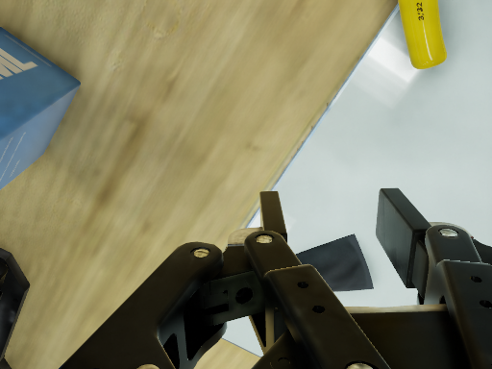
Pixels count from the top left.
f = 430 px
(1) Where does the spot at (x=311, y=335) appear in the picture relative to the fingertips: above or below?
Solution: Below
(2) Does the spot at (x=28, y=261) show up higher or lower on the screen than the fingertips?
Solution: Lower
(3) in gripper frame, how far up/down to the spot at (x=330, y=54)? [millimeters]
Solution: 56mm up
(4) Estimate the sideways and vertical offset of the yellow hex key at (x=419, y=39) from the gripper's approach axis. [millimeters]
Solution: 37mm to the right, then 63mm up
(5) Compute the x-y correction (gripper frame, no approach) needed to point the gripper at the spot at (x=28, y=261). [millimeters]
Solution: 169mm to the left, then 72mm down
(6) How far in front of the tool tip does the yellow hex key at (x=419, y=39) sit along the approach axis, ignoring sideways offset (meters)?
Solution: 0.025m
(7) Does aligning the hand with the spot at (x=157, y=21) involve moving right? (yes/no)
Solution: No
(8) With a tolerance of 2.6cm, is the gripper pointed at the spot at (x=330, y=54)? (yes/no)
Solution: No
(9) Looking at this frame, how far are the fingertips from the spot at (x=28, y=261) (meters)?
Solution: 0.199m
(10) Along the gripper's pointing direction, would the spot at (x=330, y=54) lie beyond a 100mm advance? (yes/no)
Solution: No
